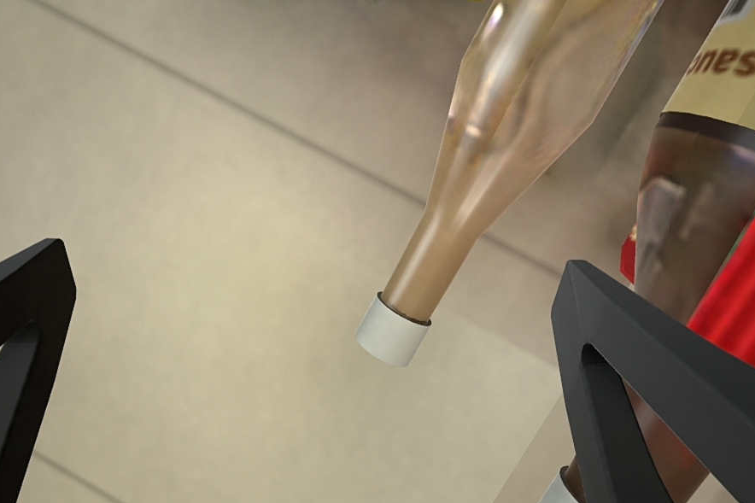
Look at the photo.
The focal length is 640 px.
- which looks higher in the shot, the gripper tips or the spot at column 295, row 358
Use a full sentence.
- In the shot, the gripper tips appear higher than the spot at column 295, row 358.
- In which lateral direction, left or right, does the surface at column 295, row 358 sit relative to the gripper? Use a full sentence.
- With the gripper as reference, the surface at column 295, row 358 sits to the left.
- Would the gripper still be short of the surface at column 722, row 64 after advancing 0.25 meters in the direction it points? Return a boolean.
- False
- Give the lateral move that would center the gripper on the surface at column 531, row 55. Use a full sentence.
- Lining my fingers up with the surface at column 531, row 55 takes a sideways move of 0.071 meters to the right.
